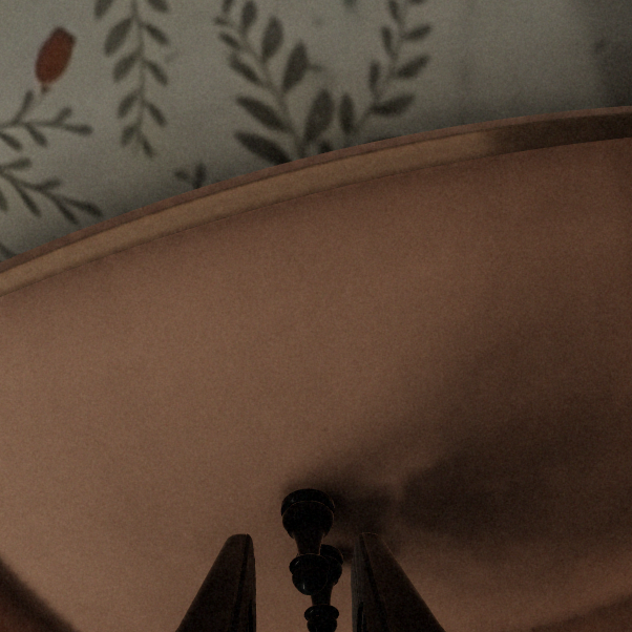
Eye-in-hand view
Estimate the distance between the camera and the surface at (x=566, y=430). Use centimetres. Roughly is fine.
10 cm.
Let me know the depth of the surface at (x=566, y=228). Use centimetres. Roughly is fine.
8 cm.
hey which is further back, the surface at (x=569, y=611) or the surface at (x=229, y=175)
The surface at (x=569, y=611).
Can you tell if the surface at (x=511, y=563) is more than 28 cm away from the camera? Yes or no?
No.
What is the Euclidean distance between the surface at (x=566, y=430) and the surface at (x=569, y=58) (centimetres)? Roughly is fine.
8 cm.
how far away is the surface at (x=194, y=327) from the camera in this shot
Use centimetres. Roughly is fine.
9 cm.
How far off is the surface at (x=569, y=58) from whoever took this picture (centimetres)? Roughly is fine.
7 cm.
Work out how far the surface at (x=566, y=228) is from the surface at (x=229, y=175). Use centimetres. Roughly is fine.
6 cm.
